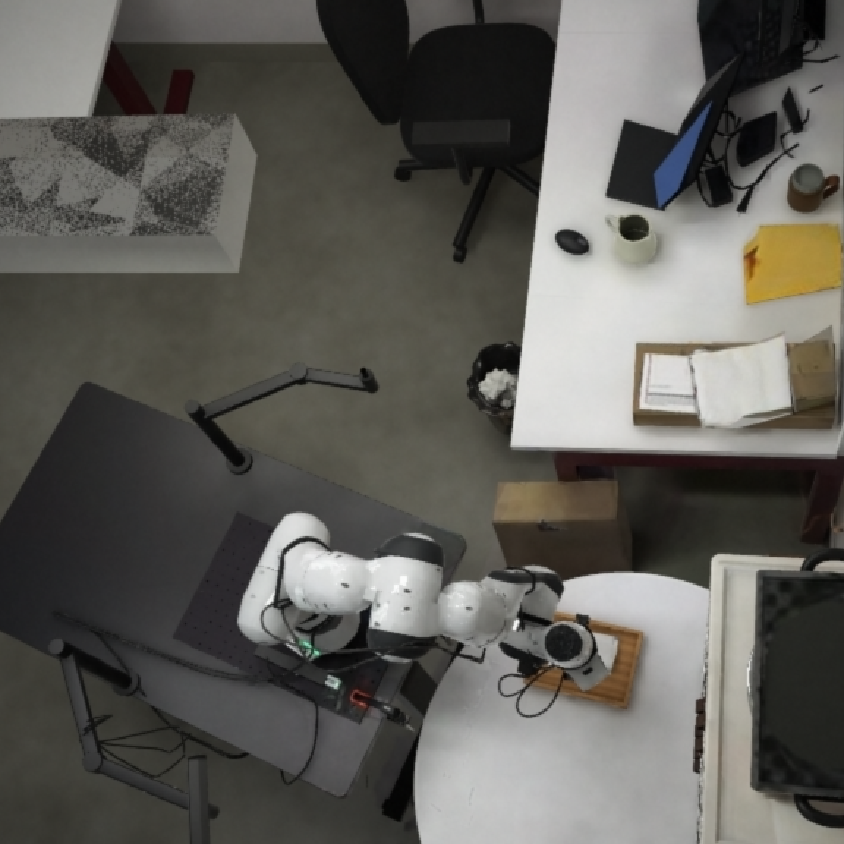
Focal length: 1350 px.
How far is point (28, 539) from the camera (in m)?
3.06
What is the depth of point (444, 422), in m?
4.05
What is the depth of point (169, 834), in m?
3.73
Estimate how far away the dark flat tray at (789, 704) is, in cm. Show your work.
Actual size ≈ 29.9 cm
Edges: (808, 571), (808, 793)
Size in pixels = 793 − 571 = 222 px
Depth = focal length × actual size / size in pixels = 1350 × 29.9 / 222 = 181.8 cm
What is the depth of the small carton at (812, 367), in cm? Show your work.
Actual size ≈ 15.5 cm
Edges: (809, 338), (817, 405)
Size in pixels = √((817 − 809)² + (405 − 338)²) = 67 px
Depth = focal length × actual size / size in pixels = 1350 × 15.5 / 67 = 312.3 cm
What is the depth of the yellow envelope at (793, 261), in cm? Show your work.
Actual size ≈ 22.8 cm
Edges: (744, 265), (842, 258)
Size in pixels = √((842 − 744)² + (265 − 258)²) = 98 px
Depth = focal length × actual size / size in pixels = 1350 × 22.8 / 98 = 314.1 cm
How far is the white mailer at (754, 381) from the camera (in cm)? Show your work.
Actual size ≈ 20.7 cm
Edges: (697, 395), (788, 373)
Size in pixels = √((788 − 697)² + (395 − 373)²) = 94 px
Depth = focal length × actual size / size in pixels = 1350 × 20.7 / 94 = 297.3 cm
